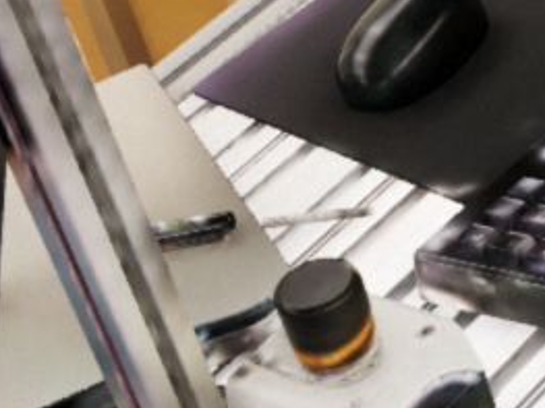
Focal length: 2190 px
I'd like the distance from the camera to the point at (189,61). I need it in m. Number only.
1.185
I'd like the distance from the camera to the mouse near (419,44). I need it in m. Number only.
1.075
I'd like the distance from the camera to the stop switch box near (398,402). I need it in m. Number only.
0.843
